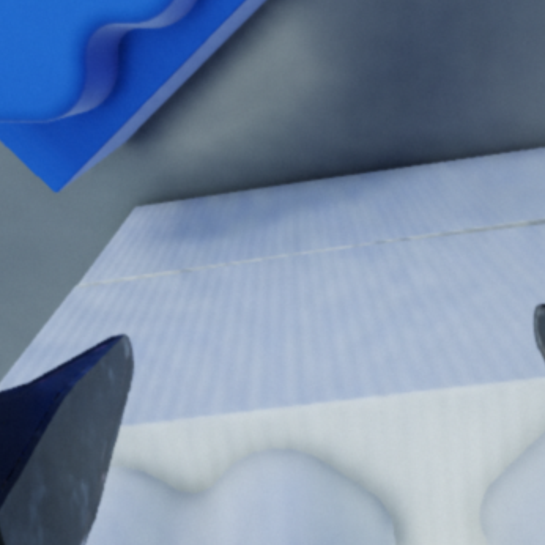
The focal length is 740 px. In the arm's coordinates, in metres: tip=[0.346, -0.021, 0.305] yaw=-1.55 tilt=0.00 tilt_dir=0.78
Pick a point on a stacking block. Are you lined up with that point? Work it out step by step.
Stacking block: at (463, 197)
Spot straight below the gripper: (302, 97)
Gap right in the picture ≈ 0.085 m
Gap up in the picture ≈ -0.051 m
Picture right, in the arm's axes = (cos(yaw), sin(yaw)) = (cos(-1.55), sin(-1.55)) = (0.021, -1.000)
Picture up, in the arm's axes = (-sin(yaw), cos(yaw)) = (1.000, 0.021)
Move = gap right · picture right + gap up · picture up = 0.085 · (0.021, -1.000) + (-0.051) · (1.000, 0.021) = (-0.049, -0.086) m
Goal = tip + move = (0.346, -0.021) + (-0.049, -0.086) = (0.297, -0.107) m
Distance to move = √((-0.049)² + (-0.086)²) = 0.099 m
Lined up (within 0.02 m)? 0.099 ≥ 0.02, so no
